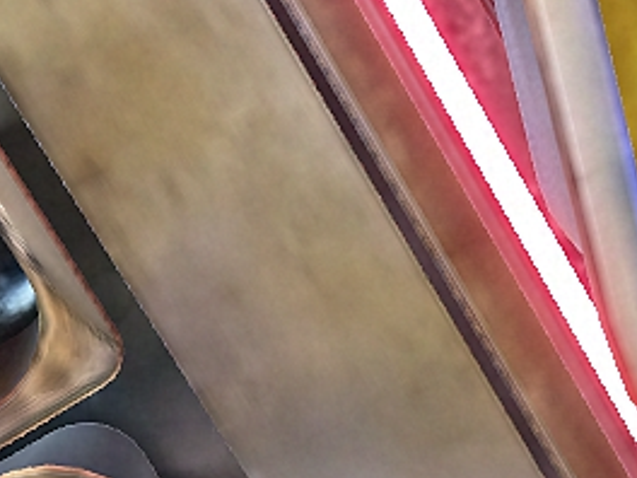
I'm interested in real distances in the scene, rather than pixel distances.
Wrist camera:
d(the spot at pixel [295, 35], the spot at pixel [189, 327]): 8.4 centimetres
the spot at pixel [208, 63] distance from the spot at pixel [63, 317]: 13.3 centimetres
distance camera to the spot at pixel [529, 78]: 20.7 centimetres
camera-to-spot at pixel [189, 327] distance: 29.9 centimetres
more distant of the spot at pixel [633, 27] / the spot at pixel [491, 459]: the spot at pixel [491, 459]
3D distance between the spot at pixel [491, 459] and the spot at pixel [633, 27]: 11.6 centimetres
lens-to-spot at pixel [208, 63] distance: 27.3 centimetres
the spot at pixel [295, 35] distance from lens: 33.1 centimetres
